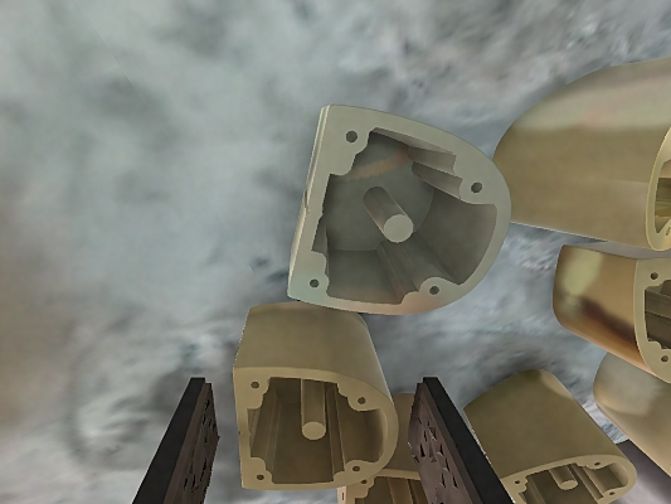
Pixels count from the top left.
To point right at the spot at pixel (293, 28), the image-frame shift for the gripper is up.
To be in line with the spot at pixel (523, 321), the fingertips should slide 3.8 inches to the right.
